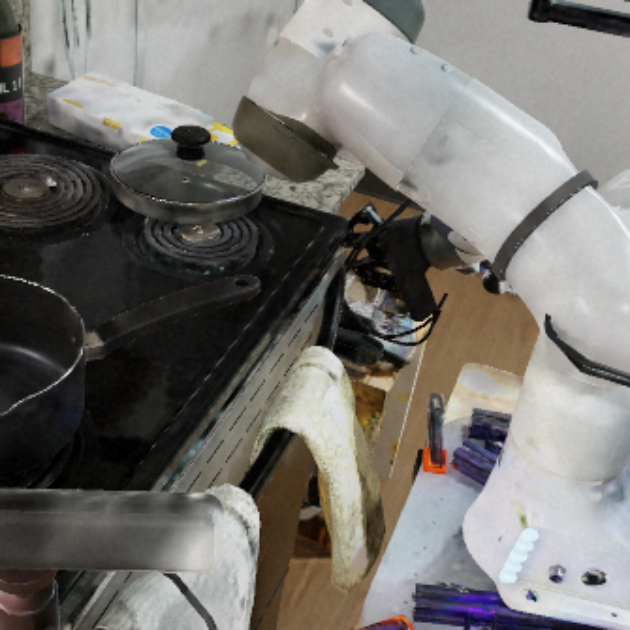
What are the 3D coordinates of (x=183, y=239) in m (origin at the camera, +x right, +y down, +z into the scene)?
(-0.161, -0.092, 1.248)

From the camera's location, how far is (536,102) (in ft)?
9.882

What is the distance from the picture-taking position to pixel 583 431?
35.48 inches

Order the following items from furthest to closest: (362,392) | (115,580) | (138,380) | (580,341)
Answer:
(362,392) → (138,380) → (115,580) → (580,341)

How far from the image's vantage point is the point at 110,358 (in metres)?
1.065

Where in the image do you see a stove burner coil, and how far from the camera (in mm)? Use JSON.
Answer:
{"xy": [29, 194], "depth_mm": 1289}

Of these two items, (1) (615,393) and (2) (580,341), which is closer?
(2) (580,341)

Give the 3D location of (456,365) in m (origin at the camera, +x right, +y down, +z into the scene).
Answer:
(0.362, 0.132, 2.666)

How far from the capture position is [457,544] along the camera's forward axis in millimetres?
1083

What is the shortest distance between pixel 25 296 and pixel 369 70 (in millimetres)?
402

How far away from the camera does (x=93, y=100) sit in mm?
1570

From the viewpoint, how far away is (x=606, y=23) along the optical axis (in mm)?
1230

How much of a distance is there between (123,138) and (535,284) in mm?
883

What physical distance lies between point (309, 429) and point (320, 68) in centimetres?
39.5

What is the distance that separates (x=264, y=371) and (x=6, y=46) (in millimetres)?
660

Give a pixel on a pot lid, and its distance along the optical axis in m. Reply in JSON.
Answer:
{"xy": [175, 164], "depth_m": 1.303}

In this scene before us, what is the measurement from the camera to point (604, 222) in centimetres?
79.3

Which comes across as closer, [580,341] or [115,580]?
[580,341]

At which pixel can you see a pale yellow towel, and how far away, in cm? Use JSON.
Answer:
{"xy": [305, 405], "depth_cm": 113.0}

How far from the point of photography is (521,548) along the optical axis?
0.966 m
